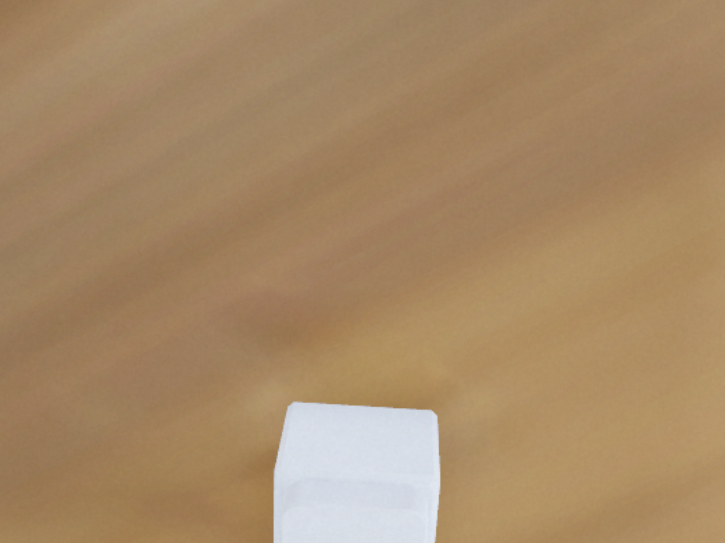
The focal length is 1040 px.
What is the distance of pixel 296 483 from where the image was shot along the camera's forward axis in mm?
125

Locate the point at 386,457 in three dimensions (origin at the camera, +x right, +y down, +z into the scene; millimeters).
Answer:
(3, 23, 128)

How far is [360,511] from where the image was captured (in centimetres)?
12.1

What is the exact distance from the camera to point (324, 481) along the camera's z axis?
125 mm

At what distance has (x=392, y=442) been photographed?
131mm

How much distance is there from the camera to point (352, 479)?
0.125 metres

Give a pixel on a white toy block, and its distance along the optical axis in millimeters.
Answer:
(339, 493), 123 millimeters

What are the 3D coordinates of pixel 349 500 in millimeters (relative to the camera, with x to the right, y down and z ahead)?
(-2, 27, 122)

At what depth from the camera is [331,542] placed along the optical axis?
123 millimetres

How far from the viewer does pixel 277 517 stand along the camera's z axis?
128mm

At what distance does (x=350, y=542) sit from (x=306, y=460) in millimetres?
11

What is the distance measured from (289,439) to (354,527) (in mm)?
15

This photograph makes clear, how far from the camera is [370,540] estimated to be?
0.402ft
